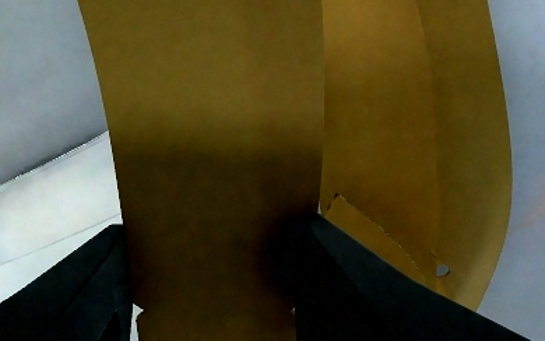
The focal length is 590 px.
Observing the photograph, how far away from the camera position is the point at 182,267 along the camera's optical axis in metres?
0.10

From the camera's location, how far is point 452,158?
0.477 ft

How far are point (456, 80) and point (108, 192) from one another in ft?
0.27

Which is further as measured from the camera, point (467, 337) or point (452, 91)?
point (452, 91)

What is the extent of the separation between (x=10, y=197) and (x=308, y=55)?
84mm

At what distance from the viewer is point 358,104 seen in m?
0.13

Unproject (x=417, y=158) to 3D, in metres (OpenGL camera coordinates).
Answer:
(0.034, 0.003, -0.142)

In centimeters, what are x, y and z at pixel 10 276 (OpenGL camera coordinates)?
(-6.4, -2.6, -13.8)

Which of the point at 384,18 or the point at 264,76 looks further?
the point at 384,18

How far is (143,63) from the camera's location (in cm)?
7.8

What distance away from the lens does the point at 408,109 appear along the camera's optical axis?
0.445 ft

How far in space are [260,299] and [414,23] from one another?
66 millimetres

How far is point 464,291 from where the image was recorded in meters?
0.17

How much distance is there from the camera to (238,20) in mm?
76

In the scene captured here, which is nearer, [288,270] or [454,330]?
[454,330]

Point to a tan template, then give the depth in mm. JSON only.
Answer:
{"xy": [480, 104], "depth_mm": 139}

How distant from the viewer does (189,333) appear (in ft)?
0.34

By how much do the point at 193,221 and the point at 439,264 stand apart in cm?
9.2
